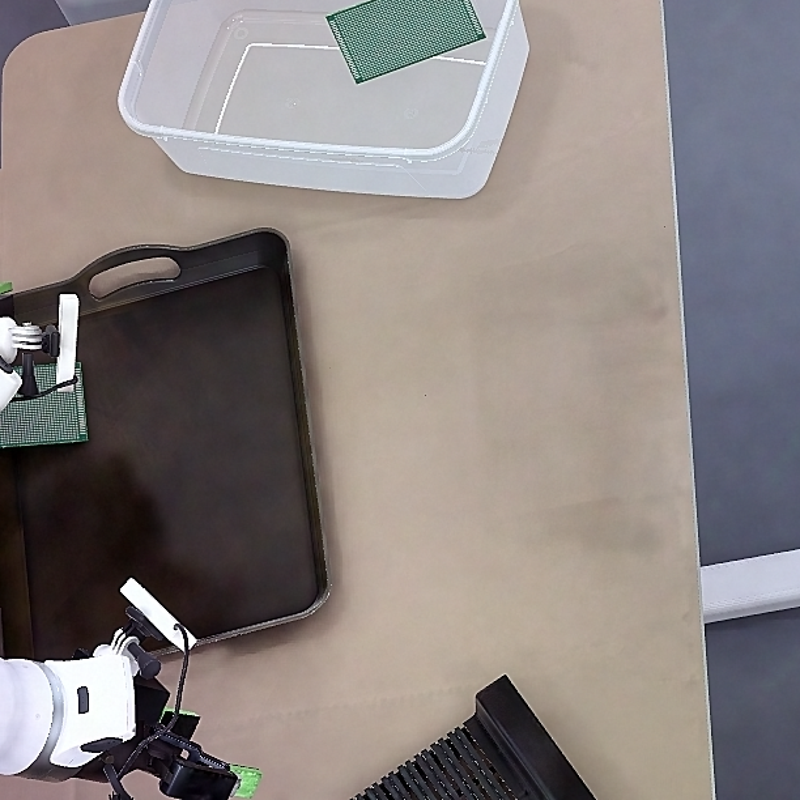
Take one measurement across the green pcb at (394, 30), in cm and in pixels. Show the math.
True span ≈ 12.0 cm
Opposite edges: (341, 50), (471, 2)
Span in the image = √((471 − 341)² + (50 − 2)²) = 139 px
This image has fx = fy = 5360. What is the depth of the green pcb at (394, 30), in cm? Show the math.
Distance = focal length × true span / span in the image = 5360 × 12.0 / 139 = 462.7 cm
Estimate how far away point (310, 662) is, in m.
4.37
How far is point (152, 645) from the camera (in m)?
4.41
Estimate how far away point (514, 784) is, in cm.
422.5
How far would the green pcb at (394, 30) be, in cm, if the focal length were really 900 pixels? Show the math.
Distance = focal length × true span / span in the image = 900 × 12.0 / 139 = 77.7 cm
